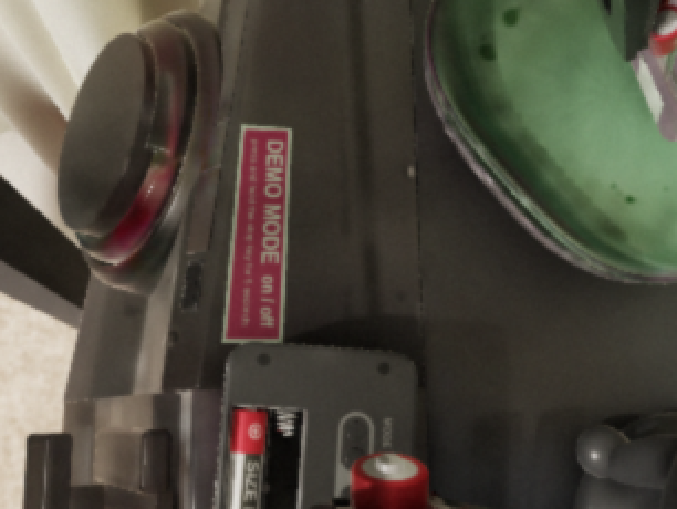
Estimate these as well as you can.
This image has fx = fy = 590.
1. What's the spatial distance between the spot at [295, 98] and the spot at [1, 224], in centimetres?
28.9
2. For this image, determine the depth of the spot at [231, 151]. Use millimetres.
216
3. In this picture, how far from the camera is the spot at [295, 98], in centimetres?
22.3
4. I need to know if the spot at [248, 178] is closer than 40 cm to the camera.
Yes.
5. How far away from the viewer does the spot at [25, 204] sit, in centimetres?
44.5
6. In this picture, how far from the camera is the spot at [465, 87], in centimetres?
21.9
